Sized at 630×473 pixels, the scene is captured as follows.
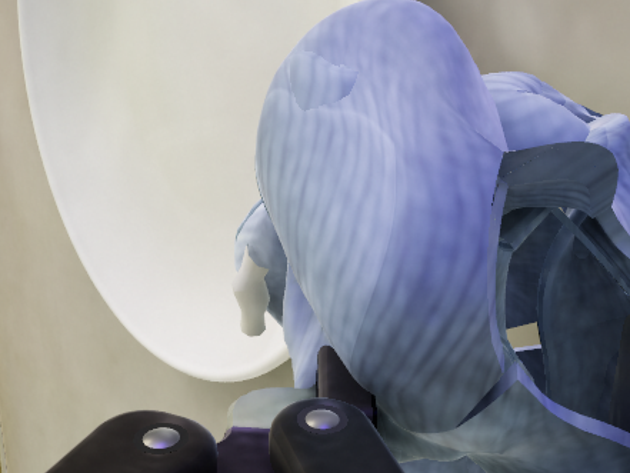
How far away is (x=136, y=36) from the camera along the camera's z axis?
1.157 ft

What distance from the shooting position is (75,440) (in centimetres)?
48.9

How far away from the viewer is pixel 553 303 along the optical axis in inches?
7.57

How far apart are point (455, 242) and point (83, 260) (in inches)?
10.67

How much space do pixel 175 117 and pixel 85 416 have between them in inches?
7.34

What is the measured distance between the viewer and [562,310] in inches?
7.66

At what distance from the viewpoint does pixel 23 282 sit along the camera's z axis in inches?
19.90

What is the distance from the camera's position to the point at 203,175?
33.5cm

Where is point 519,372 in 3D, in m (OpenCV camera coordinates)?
(0.027, 0.018, 0.144)

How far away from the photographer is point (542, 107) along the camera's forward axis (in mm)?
161

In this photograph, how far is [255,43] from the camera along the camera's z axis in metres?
0.301

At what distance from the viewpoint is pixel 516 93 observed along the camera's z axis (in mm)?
161

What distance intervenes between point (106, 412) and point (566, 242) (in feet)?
1.025

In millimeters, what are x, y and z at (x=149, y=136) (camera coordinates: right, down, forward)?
(-55, -33, 359)

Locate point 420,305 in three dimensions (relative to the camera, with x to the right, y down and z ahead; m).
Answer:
(0.012, 0.008, 0.128)
